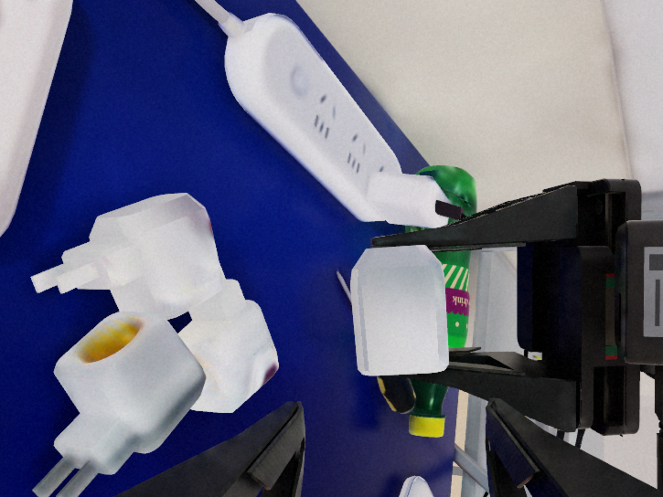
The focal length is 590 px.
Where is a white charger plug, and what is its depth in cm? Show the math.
Location: (412, 203)
Edge pixels: (366, 194), (435, 202)
Size in the image = √((435 - 366)² + (202 - 194)²) = 69 px
Real size ≈ 4.9 cm
Distance = focal length · real size / size in the image = 590 · 4.9 / 69 = 41.9 cm
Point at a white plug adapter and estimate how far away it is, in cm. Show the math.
Location: (154, 382)
Edge pixels: (59, 359), (142, 452)
Size in the image = √((142 - 59)² + (452 - 359)²) = 125 px
Real size ≈ 5.0 cm
Distance = focal length · real size / size in the image = 590 · 5.0 / 125 = 23.6 cm
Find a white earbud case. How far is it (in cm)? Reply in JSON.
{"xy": [416, 495], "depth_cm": 51.5}
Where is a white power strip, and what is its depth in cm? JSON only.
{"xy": [318, 111], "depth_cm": 36.3}
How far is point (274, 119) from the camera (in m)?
0.341
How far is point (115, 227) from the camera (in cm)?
24.1
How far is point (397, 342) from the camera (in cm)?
21.4
